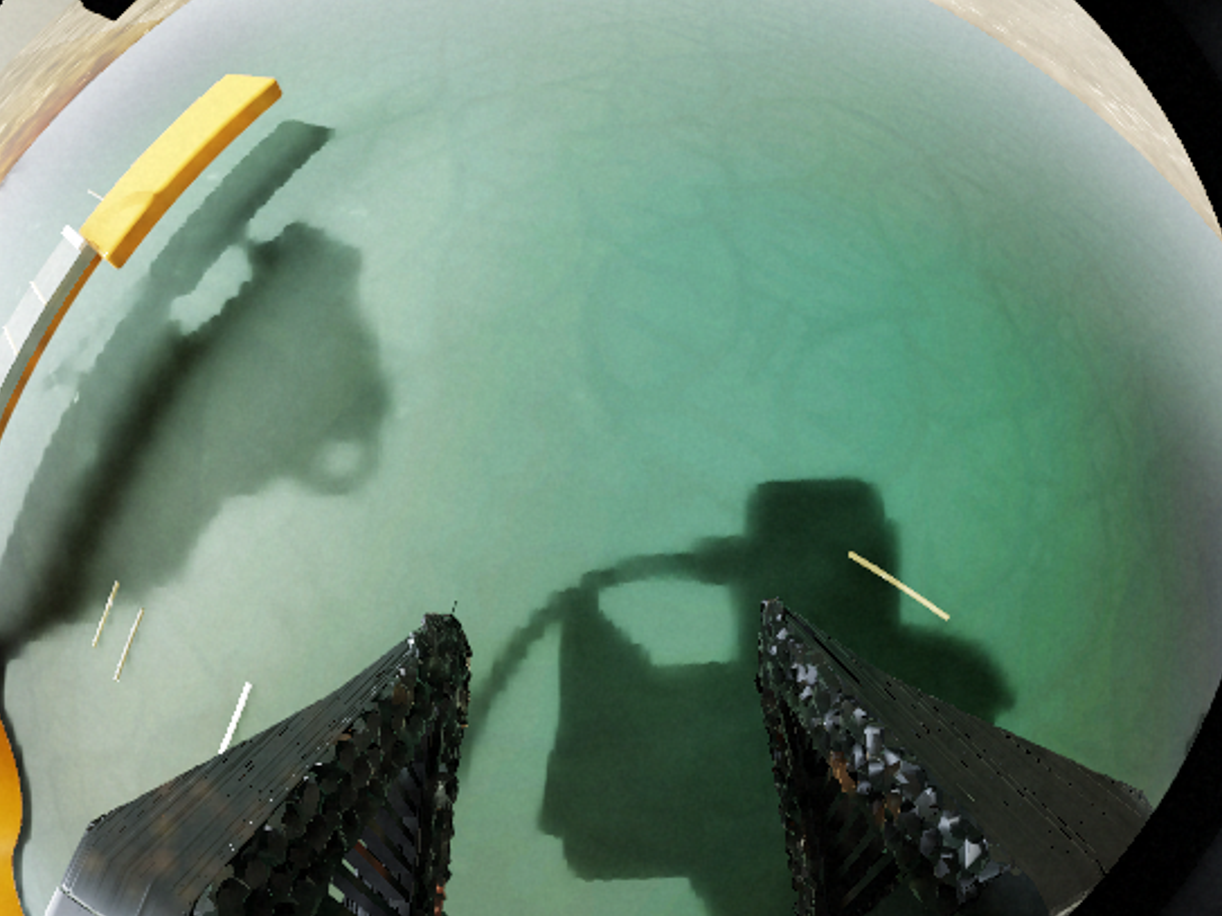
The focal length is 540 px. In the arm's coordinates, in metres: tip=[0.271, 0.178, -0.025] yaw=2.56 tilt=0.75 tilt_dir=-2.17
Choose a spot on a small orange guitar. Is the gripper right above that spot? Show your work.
Small orange guitar: pixel (136, 196)
Spot straight below the gripper: (608, 630)
Offset right in the image ≈ -0.211 m
Offset up in the image ≈ 0.168 m
Image right, in the arm's axes = (cos(yaw), sin(yaw)) = (cos(2.56), sin(2.56)) = (-0.836, 0.549)
Image up, in the arm's axes = (-sin(yaw), cos(yaw)) = (-0.549, -0.836)
Move = offset right × image right + offset up × image up = -0.211 × (-0.836, 0.549) + 0.168 × (-0.549, -0.836) = (0.084, -0.256) m
Target = tip + move = (0.271, 0.178) + (0.084, -0.256) = (0.355, -0.078) m
Distance to move = √(0.084² + (-0.256)²) = 0.269 m
Lined up (within 0.02 m)? 0.269 ≥ 0.02, so no
